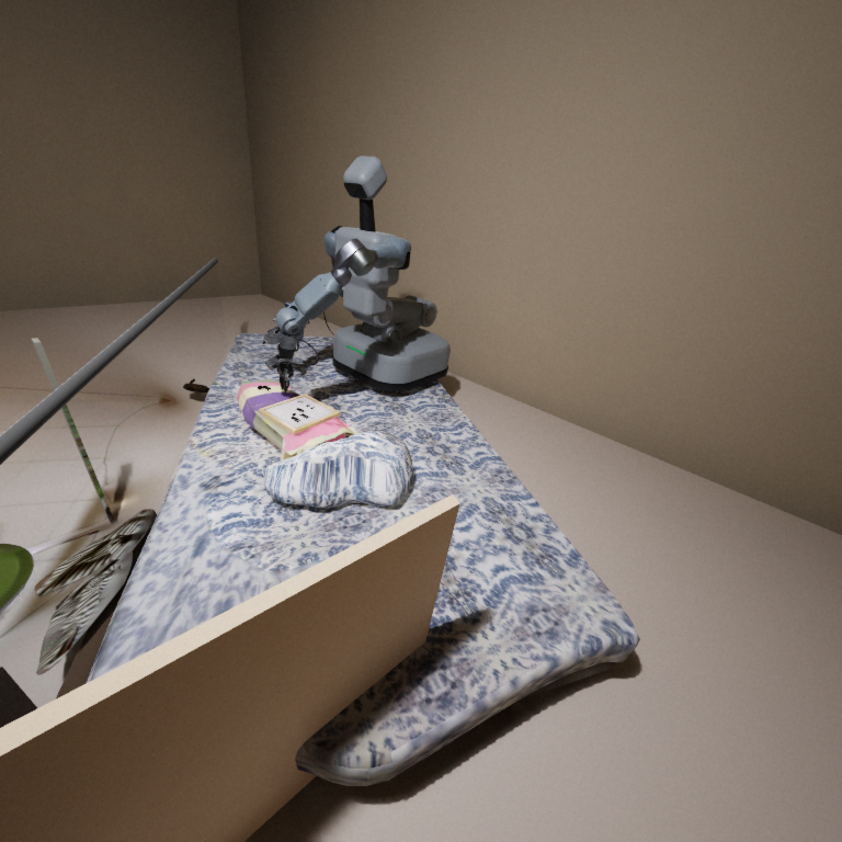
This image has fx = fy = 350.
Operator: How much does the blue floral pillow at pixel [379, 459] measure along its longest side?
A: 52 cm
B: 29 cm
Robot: A
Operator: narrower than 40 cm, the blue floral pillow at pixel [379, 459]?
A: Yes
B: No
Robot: A
